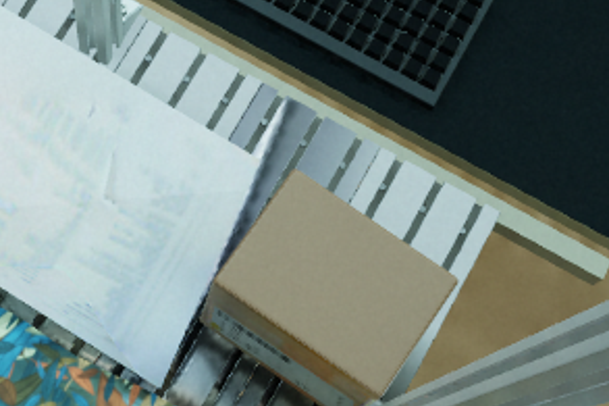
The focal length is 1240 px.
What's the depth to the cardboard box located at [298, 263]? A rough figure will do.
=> 91 centimeters
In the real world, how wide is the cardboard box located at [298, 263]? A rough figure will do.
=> 15 centimeters
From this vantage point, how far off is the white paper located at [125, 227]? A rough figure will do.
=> 102 centimeters
